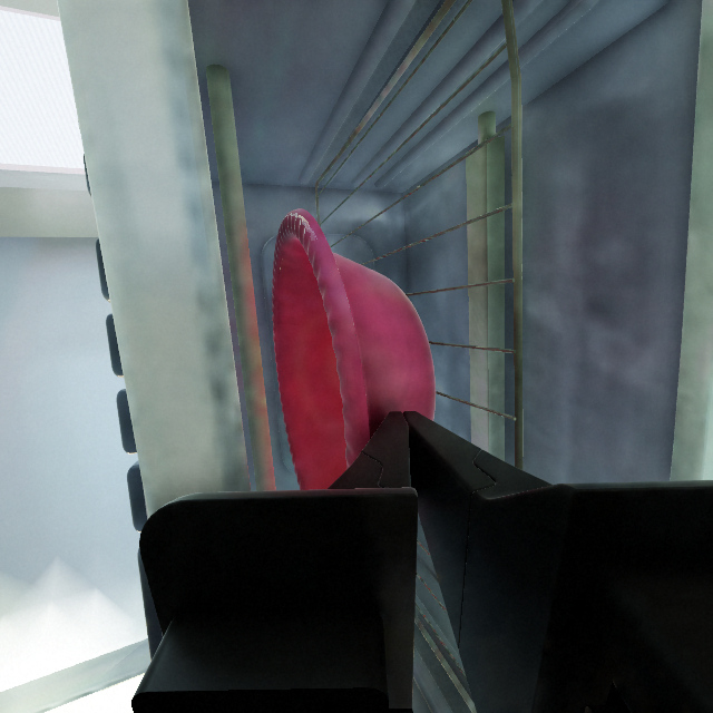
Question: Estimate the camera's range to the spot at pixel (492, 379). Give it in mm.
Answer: 192

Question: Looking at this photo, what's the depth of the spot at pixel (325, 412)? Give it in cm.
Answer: 20.8

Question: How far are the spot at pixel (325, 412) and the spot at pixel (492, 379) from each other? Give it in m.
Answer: 0.102

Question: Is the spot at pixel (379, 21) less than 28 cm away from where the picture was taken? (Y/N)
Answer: Y

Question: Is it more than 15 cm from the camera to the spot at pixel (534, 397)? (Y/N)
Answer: Y

